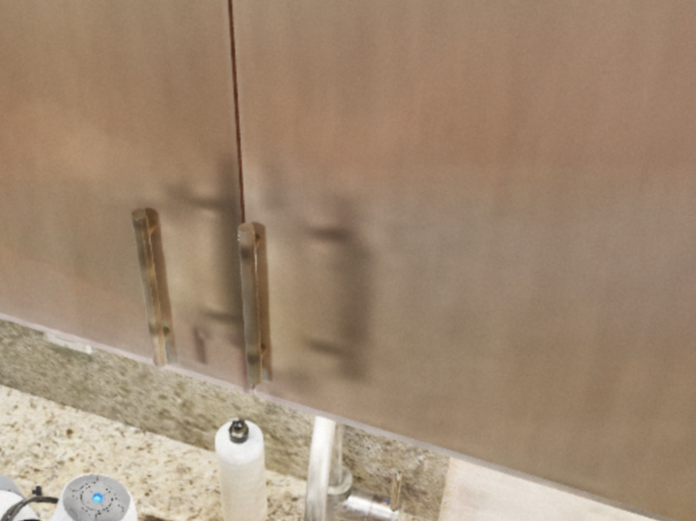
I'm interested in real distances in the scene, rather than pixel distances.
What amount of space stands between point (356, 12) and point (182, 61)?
0.475 ft

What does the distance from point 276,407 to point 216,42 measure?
34.33 inches

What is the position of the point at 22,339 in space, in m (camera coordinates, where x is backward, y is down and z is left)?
(-1.724, 0.111, 0.458)

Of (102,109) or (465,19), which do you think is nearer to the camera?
(465,19)

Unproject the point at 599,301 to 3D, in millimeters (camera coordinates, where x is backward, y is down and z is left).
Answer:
(-859, 28, -175)

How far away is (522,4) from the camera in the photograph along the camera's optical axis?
2.353 ft

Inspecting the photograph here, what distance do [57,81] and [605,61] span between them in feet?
1.333

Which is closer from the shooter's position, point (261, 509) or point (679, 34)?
point (679, 34)

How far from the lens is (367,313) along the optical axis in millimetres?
956

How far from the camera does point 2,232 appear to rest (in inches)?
41.54

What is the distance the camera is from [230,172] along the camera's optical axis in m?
0.902

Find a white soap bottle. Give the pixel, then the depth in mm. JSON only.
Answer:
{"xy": [249, 516], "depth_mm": 1631}

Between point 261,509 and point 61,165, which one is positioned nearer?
point 61,165

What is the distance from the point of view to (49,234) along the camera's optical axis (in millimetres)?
1032

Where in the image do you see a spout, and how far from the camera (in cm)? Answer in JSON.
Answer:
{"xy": [331, 434], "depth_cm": 134.7}

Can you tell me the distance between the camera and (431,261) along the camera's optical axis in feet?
2.923

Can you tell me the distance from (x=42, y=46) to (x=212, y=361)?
1.073 feet

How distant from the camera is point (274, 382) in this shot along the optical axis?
1.062 meters

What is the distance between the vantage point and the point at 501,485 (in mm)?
1467
